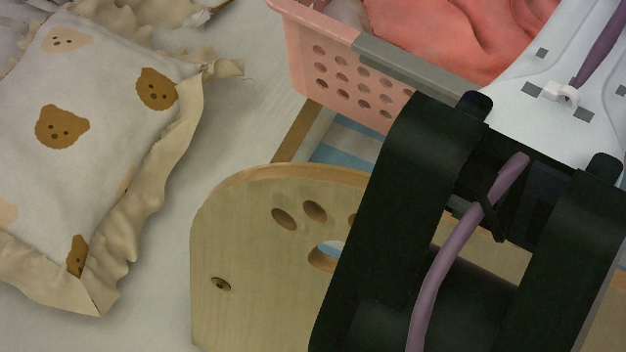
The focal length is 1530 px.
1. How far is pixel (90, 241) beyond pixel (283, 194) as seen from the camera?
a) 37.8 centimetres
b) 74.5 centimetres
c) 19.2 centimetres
c
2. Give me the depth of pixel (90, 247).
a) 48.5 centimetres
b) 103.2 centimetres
b
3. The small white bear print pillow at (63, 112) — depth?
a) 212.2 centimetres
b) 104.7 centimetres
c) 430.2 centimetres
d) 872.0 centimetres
b
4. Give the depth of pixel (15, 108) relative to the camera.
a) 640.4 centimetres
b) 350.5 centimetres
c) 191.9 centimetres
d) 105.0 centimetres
d
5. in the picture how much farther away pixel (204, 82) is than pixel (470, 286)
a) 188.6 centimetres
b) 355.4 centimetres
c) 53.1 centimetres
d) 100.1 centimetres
c
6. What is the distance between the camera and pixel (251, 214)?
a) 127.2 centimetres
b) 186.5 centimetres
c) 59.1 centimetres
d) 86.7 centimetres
d
